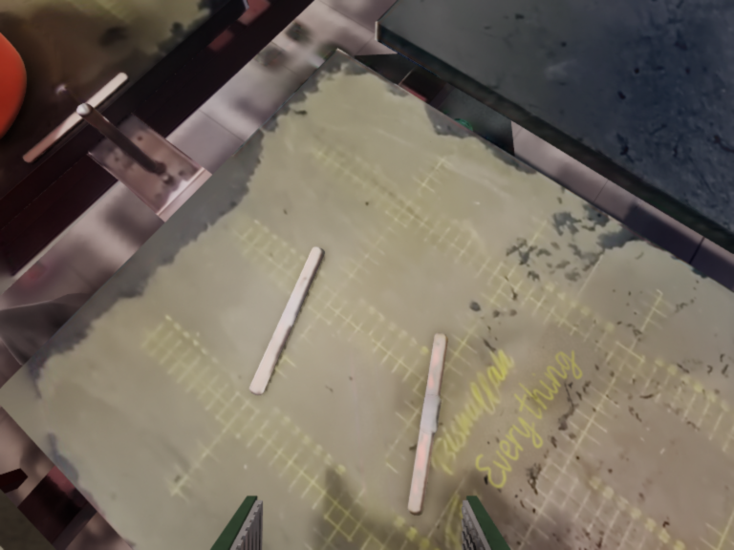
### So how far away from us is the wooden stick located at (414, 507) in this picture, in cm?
approximately 21.0 centimetres

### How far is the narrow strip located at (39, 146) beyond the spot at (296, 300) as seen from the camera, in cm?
approximately 3.7 centimetres

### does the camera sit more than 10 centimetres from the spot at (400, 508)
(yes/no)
yes

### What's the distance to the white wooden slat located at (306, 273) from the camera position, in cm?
approximately 25.1 centimetres

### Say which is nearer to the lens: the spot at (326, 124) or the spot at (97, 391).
the spot at (97, 391)

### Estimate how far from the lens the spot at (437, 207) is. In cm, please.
approximately 26.8 centimetres

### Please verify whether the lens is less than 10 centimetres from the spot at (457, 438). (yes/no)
no

